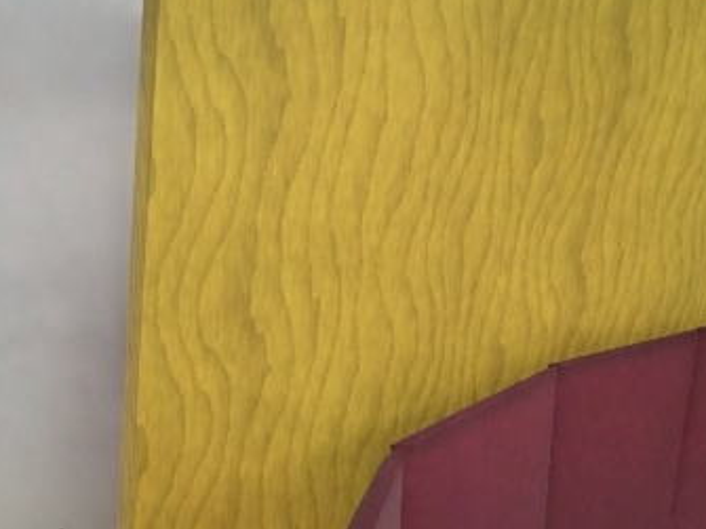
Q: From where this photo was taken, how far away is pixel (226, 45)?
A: 132 millimetres
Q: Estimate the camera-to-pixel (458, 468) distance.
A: 139 millimetres
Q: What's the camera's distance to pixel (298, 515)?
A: 154 millimetres
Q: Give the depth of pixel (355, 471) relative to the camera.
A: 161 millimetres
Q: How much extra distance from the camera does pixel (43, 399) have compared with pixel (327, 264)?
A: 44 millimetres
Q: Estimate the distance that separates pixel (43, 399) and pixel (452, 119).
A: 159 millimetres
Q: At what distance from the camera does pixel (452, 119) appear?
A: 163 millimetres
